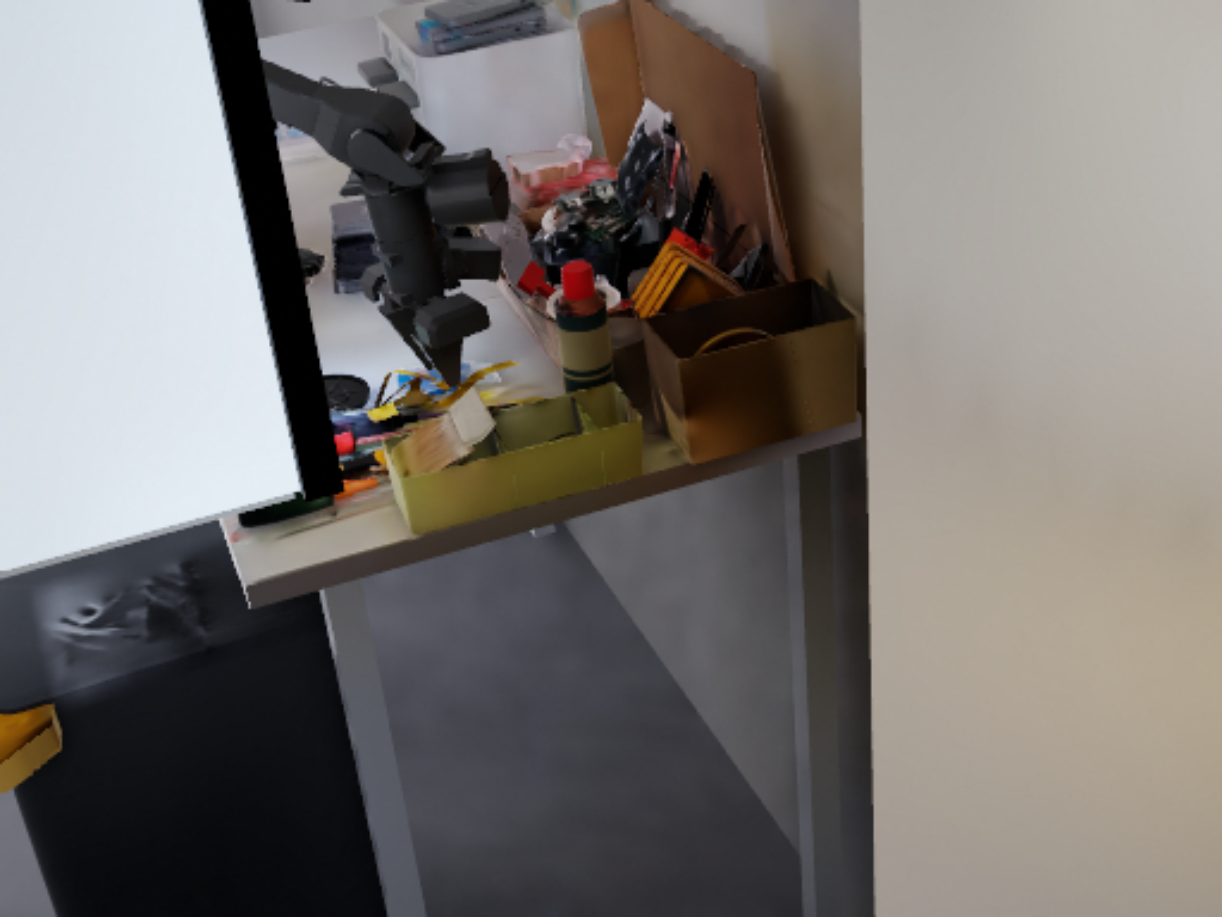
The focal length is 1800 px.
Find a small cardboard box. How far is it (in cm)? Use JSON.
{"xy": [779, 395], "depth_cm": 168.4}
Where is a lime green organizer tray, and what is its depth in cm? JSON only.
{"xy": [516, 440], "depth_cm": 170.3}
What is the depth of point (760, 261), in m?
1.808
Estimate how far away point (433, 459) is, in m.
1.616
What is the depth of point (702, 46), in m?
1.812
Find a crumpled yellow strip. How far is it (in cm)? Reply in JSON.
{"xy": [416, 380], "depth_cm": 178.8}
